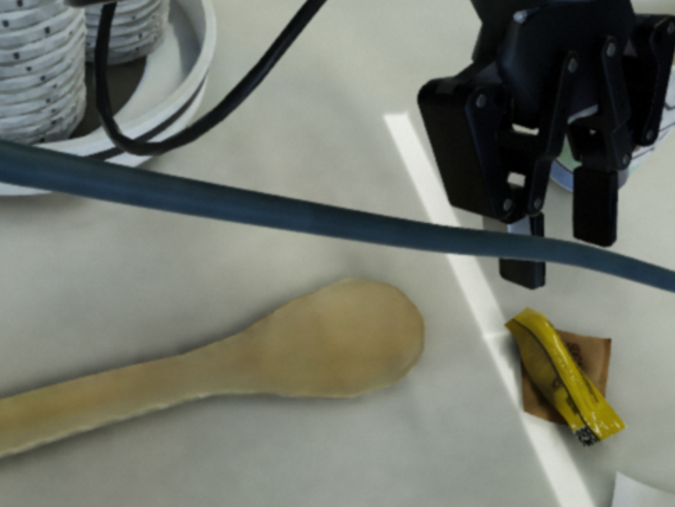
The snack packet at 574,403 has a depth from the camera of 15.3 inches.
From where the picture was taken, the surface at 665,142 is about 22.2 inches away.
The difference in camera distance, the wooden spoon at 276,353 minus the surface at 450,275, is -2.5 inches.
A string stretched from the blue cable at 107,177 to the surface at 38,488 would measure 8.1 inches.
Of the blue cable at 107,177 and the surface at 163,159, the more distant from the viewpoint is the surface at 163,159.
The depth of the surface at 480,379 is 15.9 inches.
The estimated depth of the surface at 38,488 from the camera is 12.7 inches.
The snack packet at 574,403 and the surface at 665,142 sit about 10.3 inches from each other.
